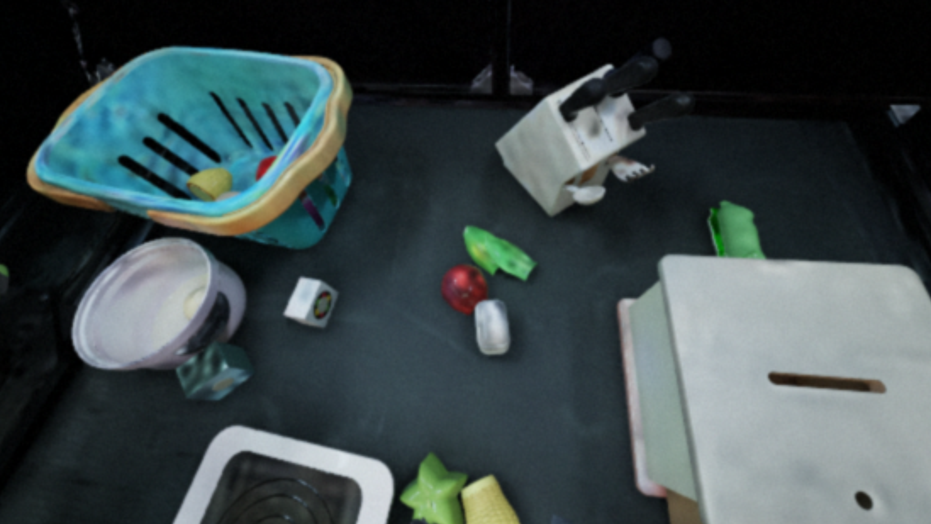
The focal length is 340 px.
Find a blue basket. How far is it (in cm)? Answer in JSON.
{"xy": [133, 109], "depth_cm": 34.9}
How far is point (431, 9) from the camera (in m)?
0.370
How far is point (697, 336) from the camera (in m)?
0.202
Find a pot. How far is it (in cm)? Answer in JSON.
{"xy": [114, 314], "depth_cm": 31.8}
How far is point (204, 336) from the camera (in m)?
0.291
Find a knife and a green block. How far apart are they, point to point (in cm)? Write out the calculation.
Knife: at (570, 111), depth ≈ 24.8 cm
Green block: at (222, 368), depth ≈ 28.7 cm
Difference in the image plane ≈ 35.1 cm
Depth difference = 28.7 − 24.8 = 3.9 cm
Straight-line distance = √(difference in the image plane² + depth difference²) = √(35.1² + 3.9²) = 35.3 cm
